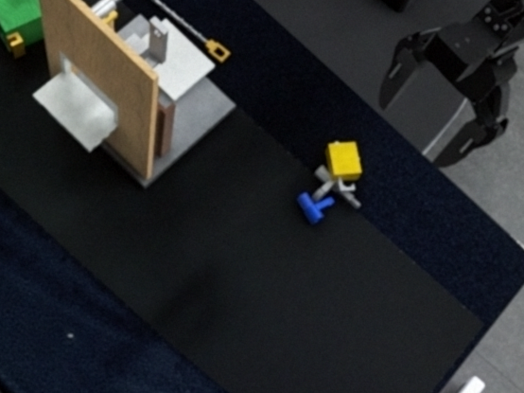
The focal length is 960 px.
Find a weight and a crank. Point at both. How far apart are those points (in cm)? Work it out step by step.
Weight: at (341, 157), depth ≈ 125.2 cm
Crank: at (334, 185), depth ≈ 126.1 cm
Offset across the image ≈ 3.7 cm
Depth offset = 126.1 - 125.2 = 0.9 cm
Distance = sqrt(offset across the image^2 + depth offset^2) = sqrt(3.7^2 + 0.9^2) = 3.8 cm
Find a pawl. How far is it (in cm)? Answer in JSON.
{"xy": [311, 211], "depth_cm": 124.3}
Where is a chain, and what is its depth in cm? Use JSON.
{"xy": [211, 45], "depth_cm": 130.4}
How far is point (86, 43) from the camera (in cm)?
101.9
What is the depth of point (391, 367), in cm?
121.6
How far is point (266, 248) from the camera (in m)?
1.237
